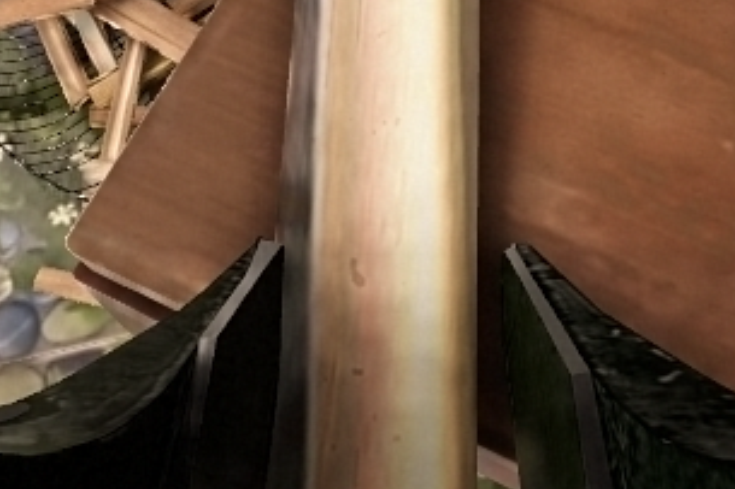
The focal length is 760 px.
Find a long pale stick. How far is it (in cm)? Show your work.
Pixel: (381, 398)
Endpoints: (281, 144), (477, 144)
Apparent size = 477 - 281 = 196 px
True size ≈ 4.0 cm
Distance from the camera = focal length * true size / apparent size = 760 * 4.0 / 196 = 15.5 cm
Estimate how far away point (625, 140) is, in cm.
16.6
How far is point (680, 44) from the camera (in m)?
0.173
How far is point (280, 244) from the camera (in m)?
0.145
